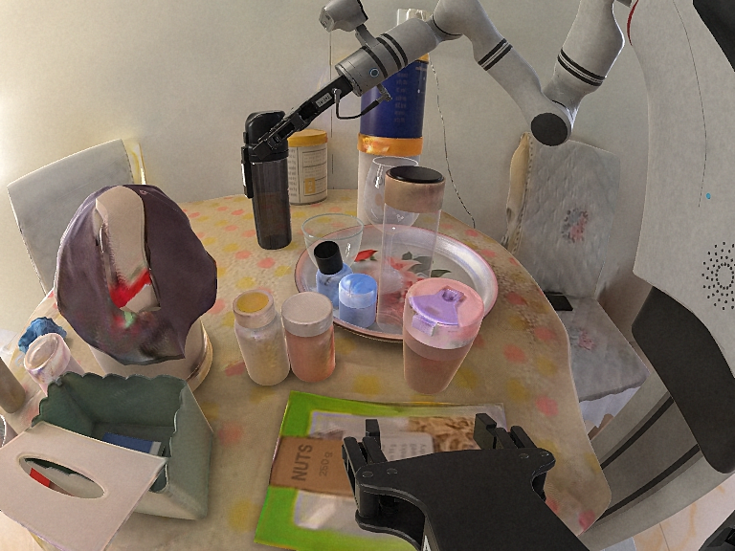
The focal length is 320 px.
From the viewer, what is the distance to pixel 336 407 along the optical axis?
311 millimetres

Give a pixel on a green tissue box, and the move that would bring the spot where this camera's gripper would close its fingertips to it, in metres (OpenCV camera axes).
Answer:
(60, 436), offset (-0.299, 0.041, -0.022)

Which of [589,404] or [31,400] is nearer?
[31,400]

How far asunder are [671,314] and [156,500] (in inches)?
16.86

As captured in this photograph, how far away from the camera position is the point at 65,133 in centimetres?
68.2

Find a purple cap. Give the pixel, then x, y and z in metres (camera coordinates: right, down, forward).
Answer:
[178, 268], at (-0.175, -0.007, 0.263)

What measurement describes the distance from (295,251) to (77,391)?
43.8cm

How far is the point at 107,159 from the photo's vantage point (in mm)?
685

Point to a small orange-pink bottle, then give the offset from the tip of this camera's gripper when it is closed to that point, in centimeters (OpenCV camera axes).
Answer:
(314, 361), offset (-9.3, -0.7, 14.5)

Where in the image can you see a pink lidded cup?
[436, 365]

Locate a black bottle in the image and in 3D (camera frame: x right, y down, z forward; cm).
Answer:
(274, 198), at (-16.2, -13.4, 53.3)

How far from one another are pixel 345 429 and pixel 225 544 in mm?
162

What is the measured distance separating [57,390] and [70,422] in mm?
38

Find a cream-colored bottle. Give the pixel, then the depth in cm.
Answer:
(263, 362), 31.4 cm

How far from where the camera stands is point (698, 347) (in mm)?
144

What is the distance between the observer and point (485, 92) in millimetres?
752

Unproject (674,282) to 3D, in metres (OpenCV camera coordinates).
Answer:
(0.215, 0.005, 0.152)

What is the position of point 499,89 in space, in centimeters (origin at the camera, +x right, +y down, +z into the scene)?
(36.9, -52.3, 74.6)

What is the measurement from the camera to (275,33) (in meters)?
0.641

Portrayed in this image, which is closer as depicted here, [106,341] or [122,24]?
[106,341]

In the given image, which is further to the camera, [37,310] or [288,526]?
[37,310]

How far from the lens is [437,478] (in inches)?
4.20

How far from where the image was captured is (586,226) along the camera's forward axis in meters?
0.859
